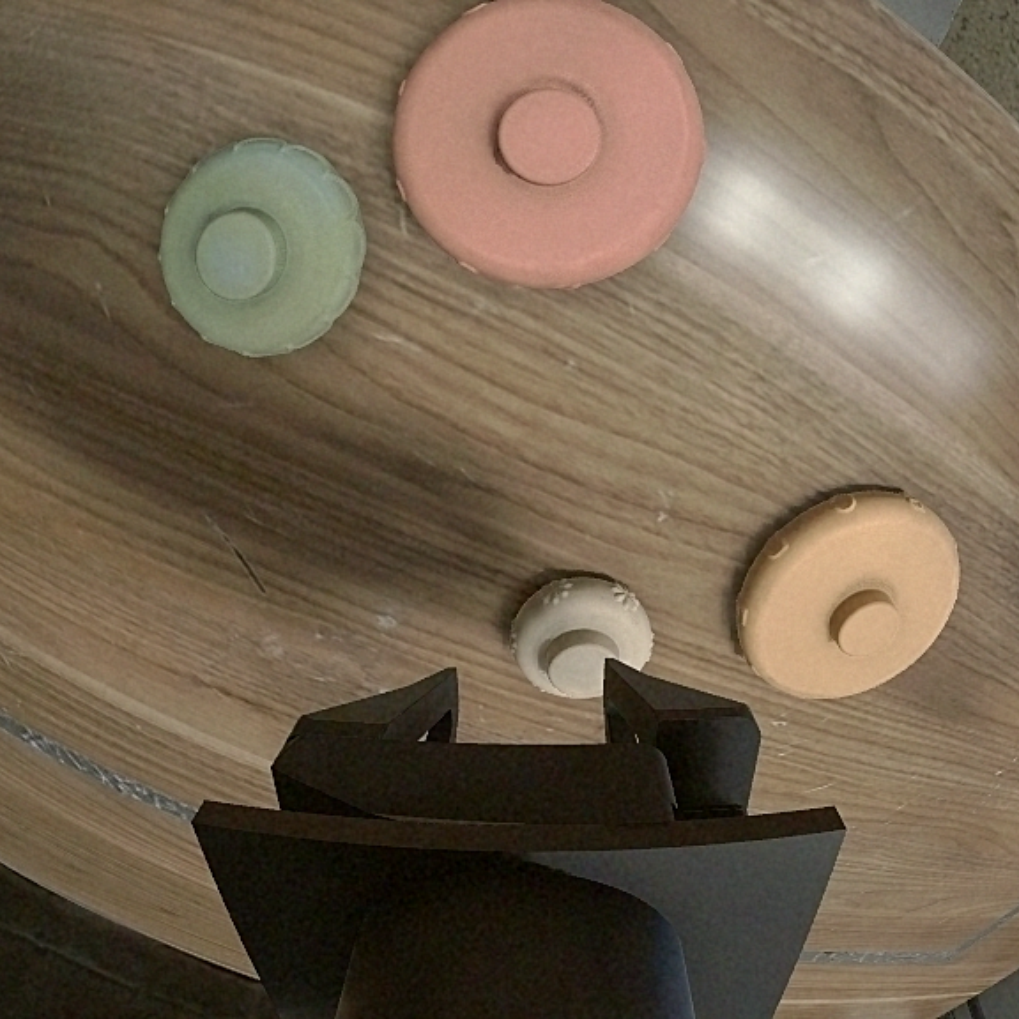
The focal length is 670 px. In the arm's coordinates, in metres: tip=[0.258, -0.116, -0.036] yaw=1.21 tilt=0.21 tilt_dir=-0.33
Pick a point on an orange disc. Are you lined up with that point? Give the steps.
Orange disc: pixel (796, 604)
Going straight down, the gripper lands at: (533, 578)
Gap right in the picture ≈ 0.094 m
Gap up in the picture ≈ -0.001 m
Picture right, in the arm's axes = (cos(yaw), sin(yaw)) = (cos(1.21), sin(1.21)) = (0.353, 0.936)
Picture up, in the arm's axes = (-sin(yaw), cos(yaw)) = (-0.936, 0.353)
Move = gap right × picture right + gap up × picture up = 0.094 × (0.353, 0.936) + (-0.001) × (-0.936, 0.353) = (0.034, 0.088) m
Target = tip + move = (0.258, -0.116) + (0.034, 0.088) = (0.292, -0.028) m
Length of the move = √(0.034² + 0.088²) = 0.094 m
Lined up (within 0.02 m)? 0.094 ≥ 0.02, so no
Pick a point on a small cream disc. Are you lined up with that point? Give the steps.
Small cream disc: pixel (570, 635)
Going straight down, the gripper lands at: (533, 578)
Gap right in the picture ≈ 0.012 m
Gap up in the picture ≈ -0.010 m
Picture right, in the arm's axes = (cos(yaw), sin(yaw)) = (cos(1.21), sin(1.21)) = (0.353, 0.936)
Picture up, in the arm's axes = (-sin(yaw), cos(yaw)) = (-0.936, 0.353)
Move = gap right × picture right + gap up × picture up = 0.012 × (0.353, 0.936) + (-0.010) × (-0.936, 0.353) = (0.014, 0.008) m
Target = tip + move = (0.258, -0.116) + (0.014, 0.008) = (0.272, -0.108) m
Length of the move = √(0.014² + 0.008²) = 0.016 m
Lined up (within 0.02 m)? 0.016 < 0.02, so yes
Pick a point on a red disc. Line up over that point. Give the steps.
Red disc: pixel (575, 191)
Going straight down, the gripper lands at: (533, 578)
Gap right in the picture ≈ 0.012 m
Gap up in the picture ≈ 0.133 m
Picture right, in the arm's axes = (cos(yaw), sin(yaw)) = (cos(1.21), sin(1.21)) = (0.353, 0.936)
Picture up, in the arm's axes = (-sin(yaw), cos(yaw)) = (-0.936, 0.353)
Move = gap right × picture right + gap up × picture up = 0.012 × (0.353, 0.936) + 0.133 × (-0.936, 0.353) = (-0.120, 0.058) m
Target = tip + move = (0.258, -0.116) + (-0.120, 0.058) = (0.138, -0.058) m
Length of the move = √((-0.120)² + 0.058²) = 0.133 m
Lined up already (within 0.02 m)? 0.133 ≥ 0.02, so no
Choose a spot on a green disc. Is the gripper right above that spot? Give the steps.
Green disc: pixel (260, 206)
Going straight down, the gripper lands at: (533, 578)
Gap right in the picture ≈ -0.075 m
Gap up in the picture ≈ 0.134 m
Picture right, in the arm's axes = (cos(yaw), sin(yaw)) = (cos(1.21), sin(1.21)) = (0.353, 0.936)
Picture up, in the arm's axes = (-sin(yaw), cos(yaw)) = (-0.936, 0.353)
Move = gap right × picture right + gap up × picture up = -0.075 × (0.353, 0.936) + 0.134 × (-0.936, 0.353) = (-0.152, -0.023) m
Target = tip + move = (0.258, -0.116) + (-0.152, -0.023) = (0.106, -0.139) m
Length of the move = √((-0.152)² + (-0.023)²) = 0.154 m
Lined up (within 0.02 m)? 0.154 ≥ 0.02, so no
